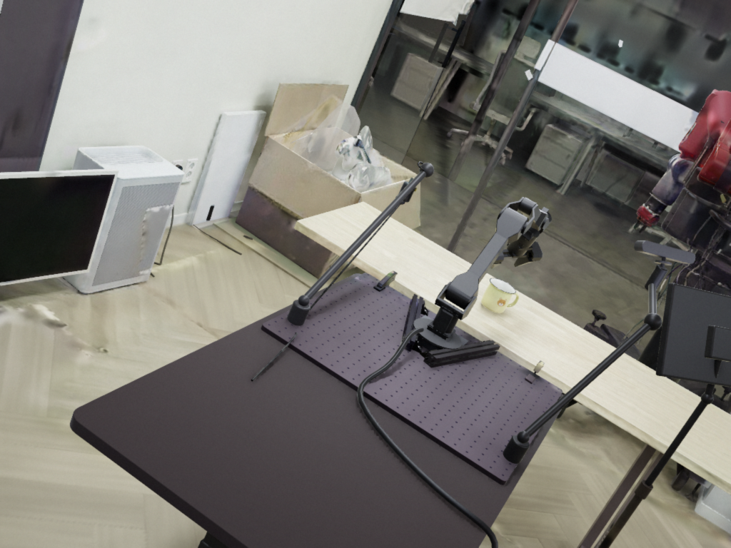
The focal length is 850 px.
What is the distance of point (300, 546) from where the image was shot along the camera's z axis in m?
1.406

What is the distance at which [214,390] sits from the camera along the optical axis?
1.698m

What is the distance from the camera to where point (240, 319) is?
357.2cm

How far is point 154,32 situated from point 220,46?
0.445m

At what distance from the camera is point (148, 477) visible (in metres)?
1.413

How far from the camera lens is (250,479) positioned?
150.4 cm

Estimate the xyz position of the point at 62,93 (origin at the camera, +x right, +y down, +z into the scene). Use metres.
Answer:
(-1.082, -0.644, 3.047)

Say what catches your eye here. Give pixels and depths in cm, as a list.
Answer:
- video light stand (628, 511): 225.4 cm
- yellow mug (497, 297): 280.9 cm
- flat white box (210, 191): 416.4 cm

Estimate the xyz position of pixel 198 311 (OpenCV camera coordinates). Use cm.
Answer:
(-68.5, 15.3, 349.1)

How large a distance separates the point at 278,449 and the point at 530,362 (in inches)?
47.00

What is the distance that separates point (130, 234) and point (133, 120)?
50.5 cm

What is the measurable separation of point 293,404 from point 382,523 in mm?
340

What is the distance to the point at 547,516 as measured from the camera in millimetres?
3187

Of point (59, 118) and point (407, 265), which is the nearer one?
point (407, 265)

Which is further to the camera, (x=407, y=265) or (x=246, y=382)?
(x=407, y=265)

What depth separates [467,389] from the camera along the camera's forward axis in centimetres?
211.5

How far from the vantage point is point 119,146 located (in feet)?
10.905

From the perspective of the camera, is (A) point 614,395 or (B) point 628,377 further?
(B) point 628,377
